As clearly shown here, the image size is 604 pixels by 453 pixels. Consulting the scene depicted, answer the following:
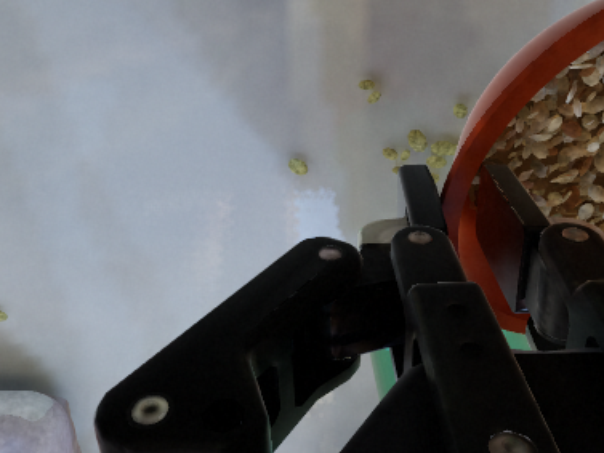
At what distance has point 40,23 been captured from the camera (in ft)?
0.649

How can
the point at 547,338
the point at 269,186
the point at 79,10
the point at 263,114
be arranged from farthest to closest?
the point at 269,186, the point at 263,114, the point at 79,10, the point at 547,338

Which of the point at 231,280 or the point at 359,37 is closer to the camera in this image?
the point at 359,37

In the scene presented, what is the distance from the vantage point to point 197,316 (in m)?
0.291

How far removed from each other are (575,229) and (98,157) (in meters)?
0.167

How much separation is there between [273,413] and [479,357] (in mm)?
40

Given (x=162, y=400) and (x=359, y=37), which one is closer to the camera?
(x=162, y=400)

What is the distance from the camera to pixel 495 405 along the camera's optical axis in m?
0.081

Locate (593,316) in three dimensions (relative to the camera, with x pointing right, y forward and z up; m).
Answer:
(0.045, 0.101, -0.014)

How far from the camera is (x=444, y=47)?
8.58 inches

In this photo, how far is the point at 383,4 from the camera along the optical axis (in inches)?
8.11

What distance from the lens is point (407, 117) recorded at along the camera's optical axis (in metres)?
0.234

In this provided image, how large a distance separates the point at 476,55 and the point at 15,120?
164 mm

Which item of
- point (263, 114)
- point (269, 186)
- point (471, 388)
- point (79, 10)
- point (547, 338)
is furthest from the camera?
point (269, 186)

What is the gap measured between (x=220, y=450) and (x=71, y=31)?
16.3cm

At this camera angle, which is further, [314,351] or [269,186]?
[269,186]

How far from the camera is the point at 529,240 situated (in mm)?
135

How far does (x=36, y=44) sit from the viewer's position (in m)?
0.202

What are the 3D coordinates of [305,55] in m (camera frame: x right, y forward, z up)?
(0.001, 0.214, 0.059)

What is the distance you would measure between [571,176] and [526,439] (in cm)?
12.1

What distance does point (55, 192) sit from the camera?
238mm

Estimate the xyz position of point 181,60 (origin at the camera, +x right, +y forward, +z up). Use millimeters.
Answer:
(-41, 210, 56)

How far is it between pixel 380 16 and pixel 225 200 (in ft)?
0.302
